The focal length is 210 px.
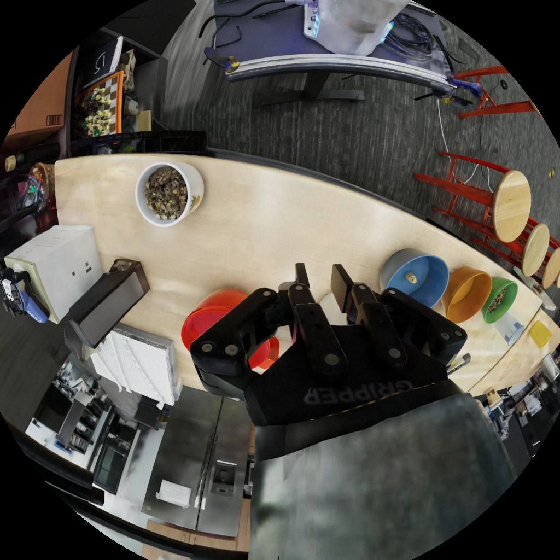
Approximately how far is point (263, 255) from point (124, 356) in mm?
435

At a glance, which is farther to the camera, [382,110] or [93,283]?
[382,110]

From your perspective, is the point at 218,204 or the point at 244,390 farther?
the point at 218,204

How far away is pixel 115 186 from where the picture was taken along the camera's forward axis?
9.76 inches

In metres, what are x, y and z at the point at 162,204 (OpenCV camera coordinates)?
(-0.147, -0.094, 0.227)

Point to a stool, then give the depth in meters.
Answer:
(503, 208), 0.486 meters

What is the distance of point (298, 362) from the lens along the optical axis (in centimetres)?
7.5

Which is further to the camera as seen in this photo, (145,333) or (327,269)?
(145,333)

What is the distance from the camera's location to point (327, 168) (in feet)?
3.544

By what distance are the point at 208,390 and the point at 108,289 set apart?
0.289 m

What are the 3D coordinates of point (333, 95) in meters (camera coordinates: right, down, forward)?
(0.290, -1.003, 0.826)

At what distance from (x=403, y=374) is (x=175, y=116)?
149.4 centimetres

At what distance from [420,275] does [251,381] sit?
352 millimetres

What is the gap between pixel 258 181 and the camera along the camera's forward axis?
254mm

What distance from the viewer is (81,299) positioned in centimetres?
23.0

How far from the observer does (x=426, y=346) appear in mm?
88

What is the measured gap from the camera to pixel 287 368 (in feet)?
0.238

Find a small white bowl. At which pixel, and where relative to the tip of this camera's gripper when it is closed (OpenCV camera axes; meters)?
(190, 177), offset (-0.133, -0.114, 0.046)

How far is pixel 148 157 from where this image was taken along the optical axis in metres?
0.230
